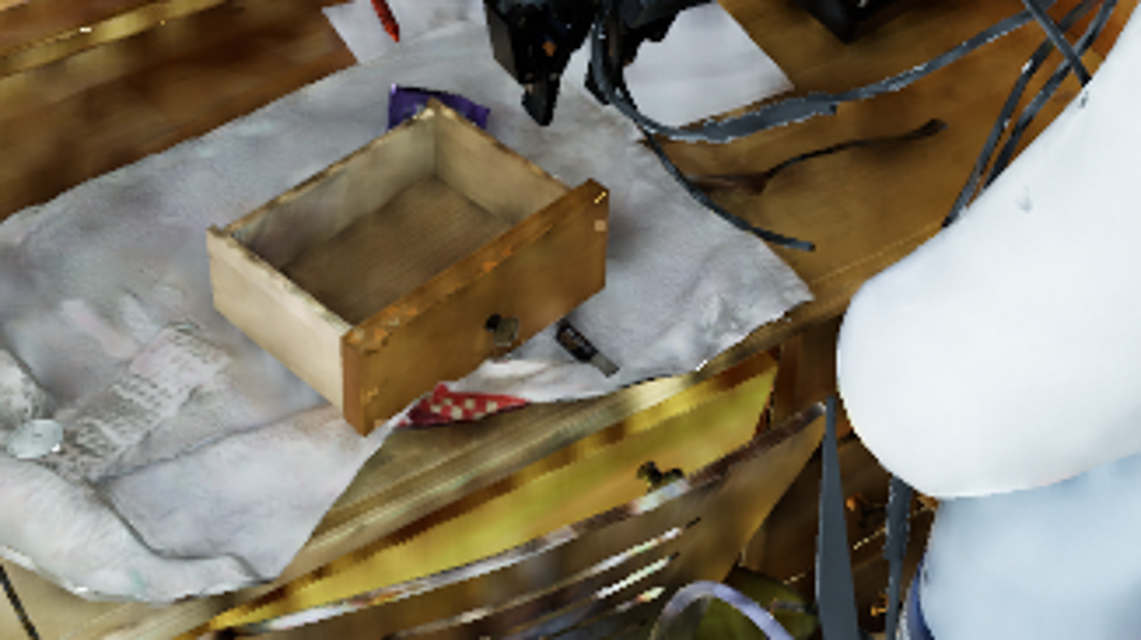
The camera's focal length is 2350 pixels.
Please work out how wide the wooden drawer @ (470, 243) is. (Unit: meters) No need to be exact.
Something like 0.2 m.
